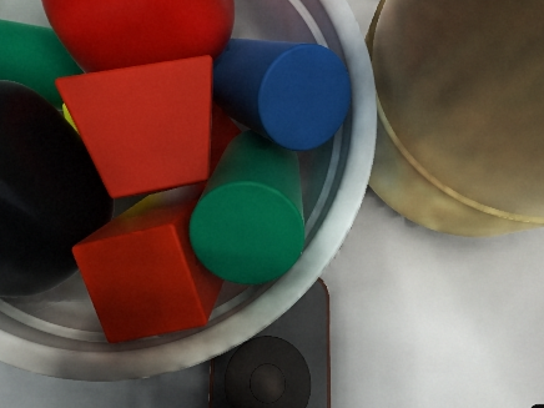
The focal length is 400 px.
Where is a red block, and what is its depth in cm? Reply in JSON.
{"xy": [156, 125], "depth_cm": 10.3}
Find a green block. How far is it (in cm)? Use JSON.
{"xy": [248, 227], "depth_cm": 9.7}
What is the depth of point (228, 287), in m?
0.135
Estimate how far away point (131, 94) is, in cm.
10.2
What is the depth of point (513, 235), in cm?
16.7
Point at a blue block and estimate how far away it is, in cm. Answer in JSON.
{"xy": [302, 99], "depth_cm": 10.8}
